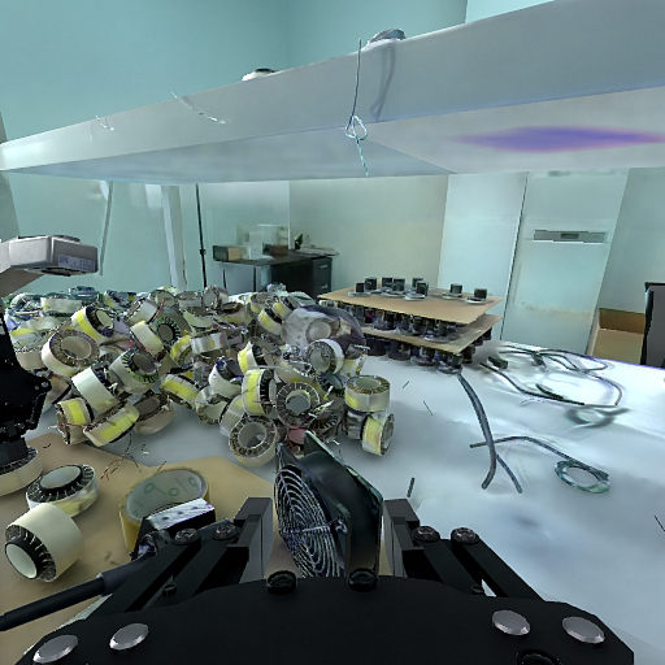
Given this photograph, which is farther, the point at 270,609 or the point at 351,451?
the point at 351,451

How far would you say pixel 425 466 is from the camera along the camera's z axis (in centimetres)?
52.5

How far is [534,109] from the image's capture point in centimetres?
26.6

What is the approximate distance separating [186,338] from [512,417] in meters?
0.637

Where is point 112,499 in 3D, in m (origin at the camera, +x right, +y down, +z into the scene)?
(-0.273, 0.207, 0.452)

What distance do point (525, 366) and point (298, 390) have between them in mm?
623

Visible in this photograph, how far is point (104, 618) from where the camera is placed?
63 mm

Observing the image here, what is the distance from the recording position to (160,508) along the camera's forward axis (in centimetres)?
43.1

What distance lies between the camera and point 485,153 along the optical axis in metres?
0.453

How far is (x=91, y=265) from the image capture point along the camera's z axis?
12.74 inches

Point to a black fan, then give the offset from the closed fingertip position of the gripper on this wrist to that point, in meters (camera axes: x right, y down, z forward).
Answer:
(344, 512), offset (0.011, 0.075, 0.158)

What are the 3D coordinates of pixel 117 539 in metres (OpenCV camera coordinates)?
(-0.234, 0.225, 0.397)

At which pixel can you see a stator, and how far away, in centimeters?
(42, 551), 33.2 centimeters

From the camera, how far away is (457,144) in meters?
0.401

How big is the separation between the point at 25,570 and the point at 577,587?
52.9 centimetres

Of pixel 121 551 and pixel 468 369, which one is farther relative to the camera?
pixel 468 369

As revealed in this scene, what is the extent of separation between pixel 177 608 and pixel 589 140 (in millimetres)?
477

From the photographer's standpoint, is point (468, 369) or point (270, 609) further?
point (468, 369)

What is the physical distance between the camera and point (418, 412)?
672 mm
